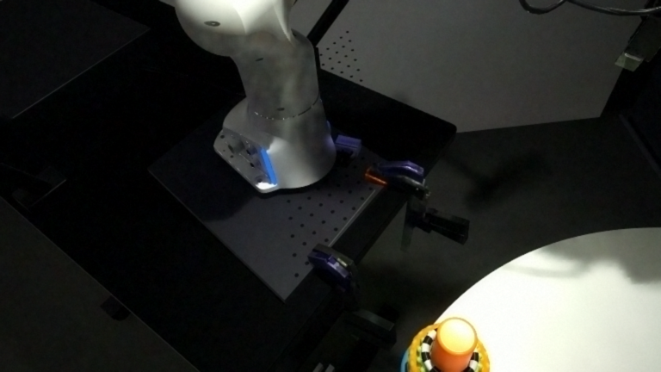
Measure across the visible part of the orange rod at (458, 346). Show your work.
Real span ≈ 3.9 cm
Opposite edges: (434, 340), (474, 350)
Span in pixels = sqrt((474 - 434)^2 + (350 - 340)^2) = 41 px
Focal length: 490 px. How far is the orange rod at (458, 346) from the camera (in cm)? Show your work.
Depth = focal length * real span / span in pixels = 490 * 3.9 / 41 = 46.6 cm
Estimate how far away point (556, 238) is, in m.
1.902
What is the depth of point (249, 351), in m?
0.674
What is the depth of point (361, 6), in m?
1.753
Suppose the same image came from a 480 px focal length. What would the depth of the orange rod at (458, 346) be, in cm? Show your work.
Depth = focal length * real span / span in pixels = 480 * 3.9 / 41 = 45.7 cm
